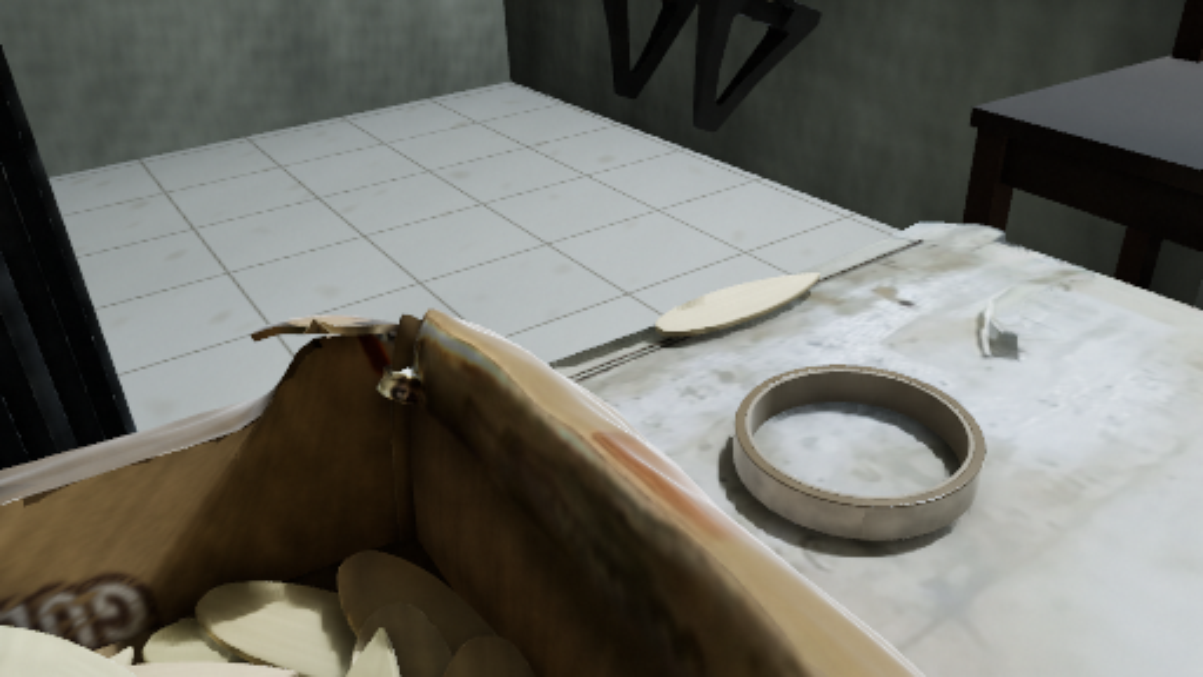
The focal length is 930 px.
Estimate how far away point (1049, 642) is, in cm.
29.5
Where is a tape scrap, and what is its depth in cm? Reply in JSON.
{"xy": [1002, 320], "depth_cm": 45.9}
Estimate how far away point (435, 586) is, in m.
0.300
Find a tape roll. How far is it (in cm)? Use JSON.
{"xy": [776, 400], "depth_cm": 40.4}
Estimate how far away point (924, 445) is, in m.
0.386
